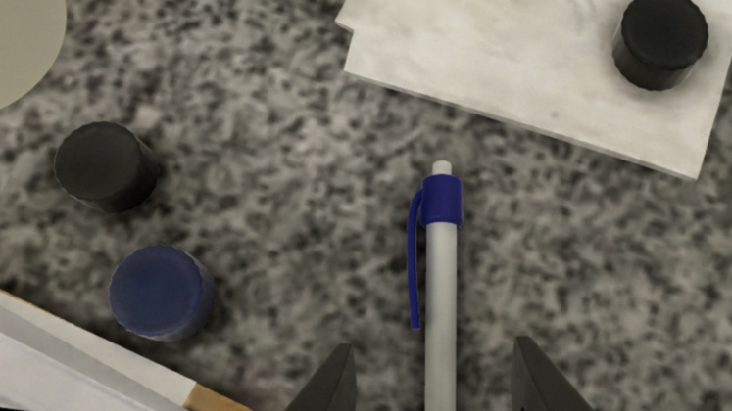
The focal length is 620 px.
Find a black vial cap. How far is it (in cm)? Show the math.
Location: (664, 43)
Edge pixels: (620, 19), (697, 61)
Size in pixels = √((697 - 620)² + (61 - 19)²) = 88 px
Actual size ≈ 2.6 cm
Distance from the camera = focal length · actual size / size in pixels = 620 · 2.6 / 88 = 18.3 cm
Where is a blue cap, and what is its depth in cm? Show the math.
Location: (163, 309)
Edge pixels: (142, 336), (182, 250)
Size in pixels = √((182 - 142)² + (336 - 250)²) = 95 px
Actual size ≈ 2.5 cm
Distance from the camera = focal length · actual size / size in pixels = 620 · 2.5 / 95 = 16.3 cm
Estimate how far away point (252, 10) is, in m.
0.203
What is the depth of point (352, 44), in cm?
19.7
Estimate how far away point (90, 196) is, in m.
0.175
